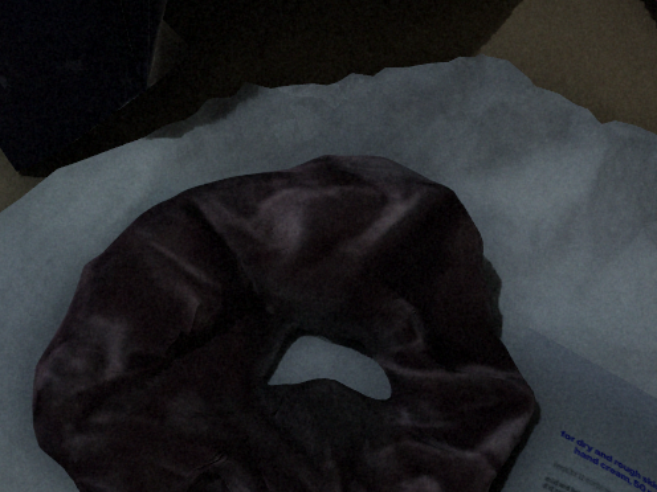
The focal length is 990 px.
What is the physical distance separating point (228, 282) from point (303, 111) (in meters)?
0.058

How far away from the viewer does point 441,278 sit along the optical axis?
0.210 metres

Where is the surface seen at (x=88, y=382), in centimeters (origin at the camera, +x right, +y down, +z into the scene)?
(-4.8, 2.7, 19.9)

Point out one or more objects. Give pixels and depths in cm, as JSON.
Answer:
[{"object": "purple scrunchie", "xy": [138, 335], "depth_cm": 20.0}]

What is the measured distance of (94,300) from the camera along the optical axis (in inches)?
8.00

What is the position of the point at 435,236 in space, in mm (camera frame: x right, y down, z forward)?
(23, -2, 210)

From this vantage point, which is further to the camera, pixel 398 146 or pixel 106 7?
pixel 398 146

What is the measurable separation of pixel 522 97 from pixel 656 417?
8.6 cm

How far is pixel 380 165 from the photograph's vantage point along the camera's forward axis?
22.3 cm

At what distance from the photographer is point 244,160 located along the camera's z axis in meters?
0.242

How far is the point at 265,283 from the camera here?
0.211m

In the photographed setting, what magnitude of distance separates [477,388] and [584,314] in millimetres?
49

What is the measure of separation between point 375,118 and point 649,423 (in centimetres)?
9.8

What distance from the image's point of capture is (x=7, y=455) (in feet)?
0.661

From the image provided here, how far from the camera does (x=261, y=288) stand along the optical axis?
0.213 metres

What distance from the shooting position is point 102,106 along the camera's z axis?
8.72 inches

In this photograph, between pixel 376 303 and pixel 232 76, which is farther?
pixel 232 76

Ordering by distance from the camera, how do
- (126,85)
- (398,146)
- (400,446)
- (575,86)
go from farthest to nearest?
(575,86)
(398,146)
(126,85)
(400,446)
